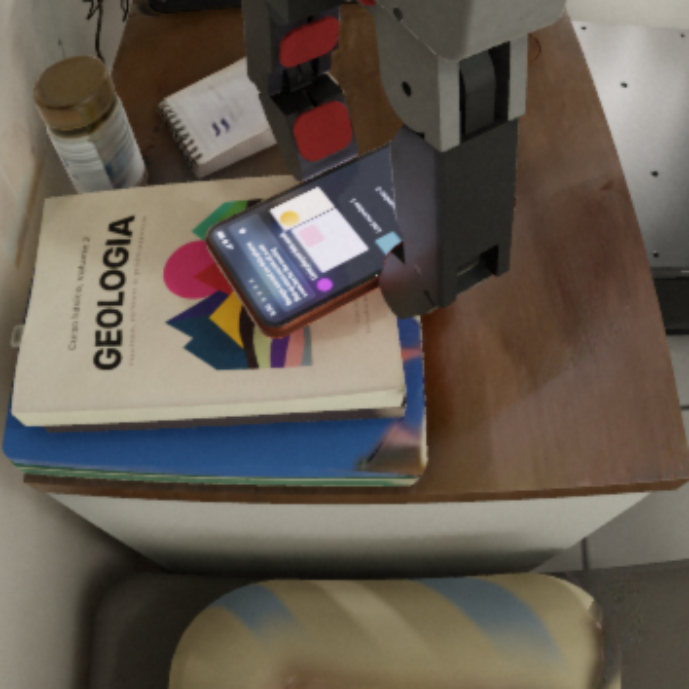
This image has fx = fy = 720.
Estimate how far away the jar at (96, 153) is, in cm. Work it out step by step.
Actual span ≈ 5.4 cm
Edges: (66, 167), (134, 137)
Span in pixels = √((134 − 66)² + (167 − 137)²) = 74 px
Distance = focal length × actual span / span in pixels = 720 × 5.4 / 74 = 52.5 cm
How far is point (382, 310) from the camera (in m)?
0.417
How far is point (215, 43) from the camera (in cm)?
64.9
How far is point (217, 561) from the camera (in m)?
0.701
